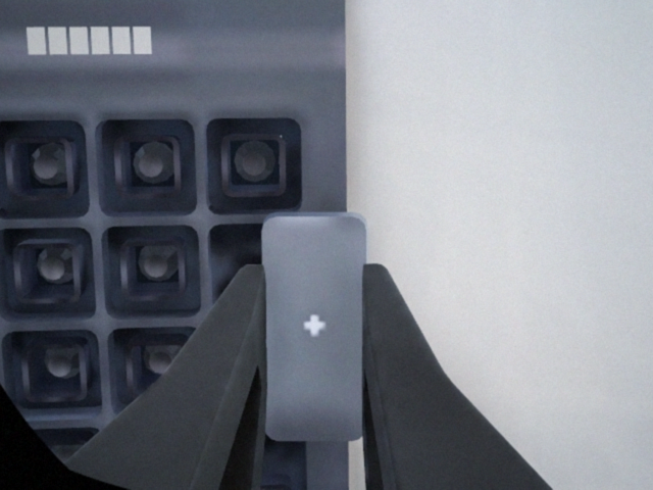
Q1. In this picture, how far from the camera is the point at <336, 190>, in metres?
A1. 0.160 metres

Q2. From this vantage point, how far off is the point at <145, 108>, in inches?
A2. 6.1 inches

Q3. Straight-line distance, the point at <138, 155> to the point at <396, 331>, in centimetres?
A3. 7.9 centimetres

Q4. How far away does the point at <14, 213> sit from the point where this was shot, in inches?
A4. 6.4 inches

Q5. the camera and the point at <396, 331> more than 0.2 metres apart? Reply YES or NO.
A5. NO

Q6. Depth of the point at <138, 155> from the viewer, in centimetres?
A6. 16.5 centimetres

